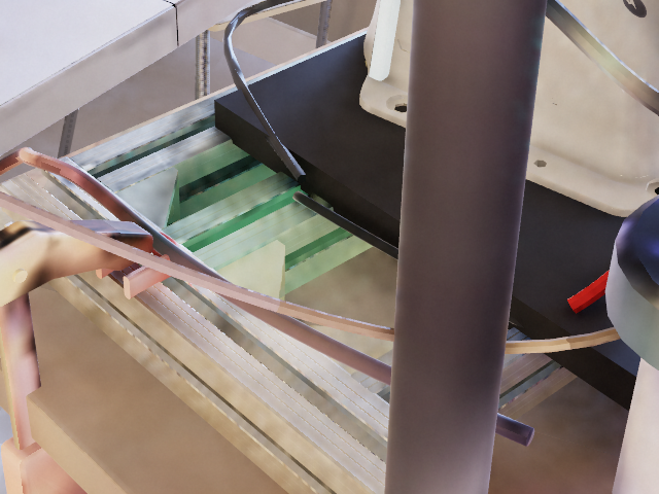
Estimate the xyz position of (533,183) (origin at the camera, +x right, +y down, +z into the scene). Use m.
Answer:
(0.093, -0.029, 0.630)

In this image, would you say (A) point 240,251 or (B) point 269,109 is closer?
(A) point 240,251

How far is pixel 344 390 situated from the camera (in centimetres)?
54.3

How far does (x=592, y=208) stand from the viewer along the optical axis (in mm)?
616

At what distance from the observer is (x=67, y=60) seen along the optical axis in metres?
0.82

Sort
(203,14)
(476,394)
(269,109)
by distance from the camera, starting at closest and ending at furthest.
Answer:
(476,394)
(269,109)
(203,14)

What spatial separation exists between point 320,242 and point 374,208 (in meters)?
0.05

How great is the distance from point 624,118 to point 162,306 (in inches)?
8.56

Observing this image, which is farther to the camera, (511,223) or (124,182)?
(124,182)

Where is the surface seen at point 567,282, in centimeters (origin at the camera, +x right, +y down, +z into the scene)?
(9.8, 1.5, 57.5)

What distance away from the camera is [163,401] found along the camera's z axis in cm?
58.9

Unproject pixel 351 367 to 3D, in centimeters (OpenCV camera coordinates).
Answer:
(0.9, 4.6, 53.5)

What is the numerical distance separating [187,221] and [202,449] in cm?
11.2

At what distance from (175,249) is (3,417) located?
3.364 feet

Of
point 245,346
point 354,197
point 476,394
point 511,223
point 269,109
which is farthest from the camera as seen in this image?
point 269,109

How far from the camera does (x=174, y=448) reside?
1.863 feet

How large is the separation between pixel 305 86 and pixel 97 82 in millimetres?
203

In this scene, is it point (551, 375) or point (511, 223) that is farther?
point (551, 375)

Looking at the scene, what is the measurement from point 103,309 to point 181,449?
0.268 feet

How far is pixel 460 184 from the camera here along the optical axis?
334 mm

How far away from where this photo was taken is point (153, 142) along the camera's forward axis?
679 mm

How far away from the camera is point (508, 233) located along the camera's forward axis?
348 millimetres

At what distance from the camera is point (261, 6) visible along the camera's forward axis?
755 millimetres
